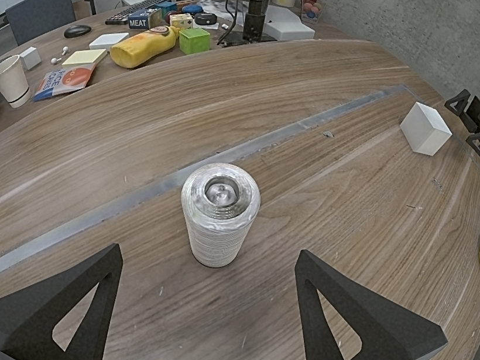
How far away from the fingertips is the white string spool? In m, please. No need to be exact. 0.03 m.
Is the spot at pixel column 328, row 130 left or right of the gripper, and by how much? In m, please. No need to be exact. Right by 0.17 m.
I'm teleoperating. How do I nudge the gripper in its own frame to get to the spot at pixel column 139, row 281? In m, please. No need to be exact. Left by 0.07 m; down by 0.09 m; forward by 0.06 m.
How far in front of the tool tip does the spot at pixel column 328, row 130 sit along the gripper's pointing direction, ignoring sideways offset? In m, please. No need to be exact. 0.25 m.
